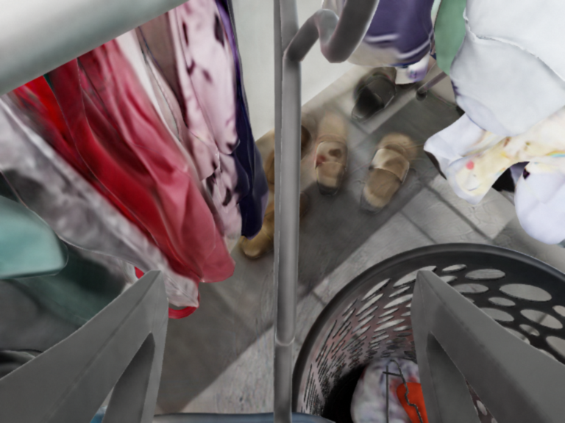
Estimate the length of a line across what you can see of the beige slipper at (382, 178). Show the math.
Real span ≈ 8.3 cm
Edges: (369, 172), (399, 187)
Span in pixels = √((399 - 369)² + (187 - 172)²) = 34 px
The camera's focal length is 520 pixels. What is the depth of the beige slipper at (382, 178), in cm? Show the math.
Distance = focal length · real span / span in pixels = 520 · 8.3 / 34 = 126.9 cm
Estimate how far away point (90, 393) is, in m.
0.081
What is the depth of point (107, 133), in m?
0.436
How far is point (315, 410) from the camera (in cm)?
90.8
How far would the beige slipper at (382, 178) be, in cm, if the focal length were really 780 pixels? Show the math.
Distance = focal length · real span / span in pixels = 780 · 8.3 / 34 = 190.4 cm
